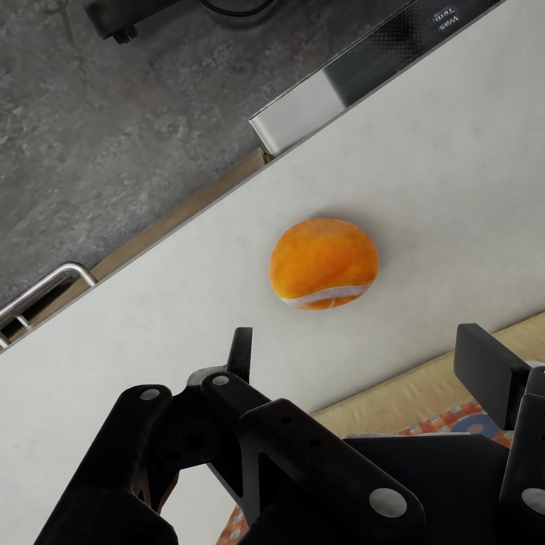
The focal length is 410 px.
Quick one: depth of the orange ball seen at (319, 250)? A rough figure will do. about 18 cm
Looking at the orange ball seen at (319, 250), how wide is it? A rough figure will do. about 5 cm
